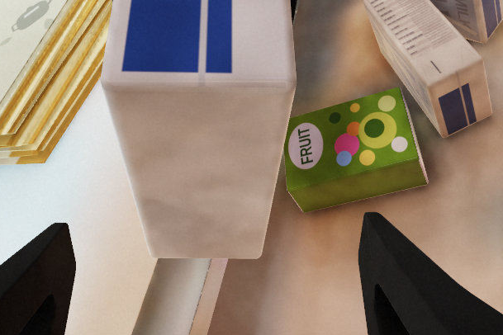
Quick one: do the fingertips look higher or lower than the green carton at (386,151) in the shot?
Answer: lower
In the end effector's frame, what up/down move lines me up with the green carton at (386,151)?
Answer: down by 13.6 cm
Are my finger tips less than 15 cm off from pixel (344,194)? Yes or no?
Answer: no
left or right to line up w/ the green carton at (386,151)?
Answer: right
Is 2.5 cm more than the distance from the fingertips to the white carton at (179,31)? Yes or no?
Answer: no
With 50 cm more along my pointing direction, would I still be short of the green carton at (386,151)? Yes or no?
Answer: no
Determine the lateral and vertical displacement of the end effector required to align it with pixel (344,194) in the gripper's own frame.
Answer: right by 7.9 cm / down by 17.3 cm
